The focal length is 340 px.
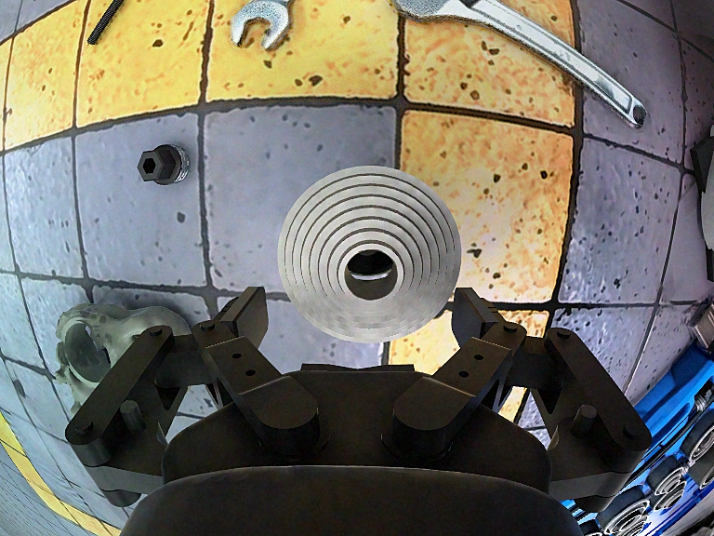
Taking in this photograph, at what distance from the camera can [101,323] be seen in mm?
229

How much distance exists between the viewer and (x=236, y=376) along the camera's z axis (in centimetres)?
7.2

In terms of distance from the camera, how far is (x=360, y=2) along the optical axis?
20.0 cm

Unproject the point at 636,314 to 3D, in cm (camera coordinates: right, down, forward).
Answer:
(30.2, 5.0, 27.4)

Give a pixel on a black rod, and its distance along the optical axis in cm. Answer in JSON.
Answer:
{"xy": [101, 21], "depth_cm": 18.6}

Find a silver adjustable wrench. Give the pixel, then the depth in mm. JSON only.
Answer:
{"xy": [502, 14], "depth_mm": 190}

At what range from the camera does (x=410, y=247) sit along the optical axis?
11.9cm

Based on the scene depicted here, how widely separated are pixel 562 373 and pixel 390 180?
8.9 cm

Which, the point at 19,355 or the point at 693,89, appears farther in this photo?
the point at 19,355

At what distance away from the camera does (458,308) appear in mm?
139

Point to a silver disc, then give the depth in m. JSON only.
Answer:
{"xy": [359, 193], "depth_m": 0.121}

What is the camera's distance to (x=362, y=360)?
0.950 feet

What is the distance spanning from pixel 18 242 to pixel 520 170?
546mm

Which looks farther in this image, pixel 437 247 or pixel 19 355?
pixel 19 355

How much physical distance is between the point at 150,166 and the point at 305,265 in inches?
7.03

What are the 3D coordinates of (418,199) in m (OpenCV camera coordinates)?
(0.023, -0.026, 0.124)

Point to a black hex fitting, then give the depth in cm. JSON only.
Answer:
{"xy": [167, 164], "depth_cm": 21.0}

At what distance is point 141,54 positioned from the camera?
209mm

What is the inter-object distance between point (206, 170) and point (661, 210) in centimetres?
42.9

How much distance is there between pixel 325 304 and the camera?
12.9 cm
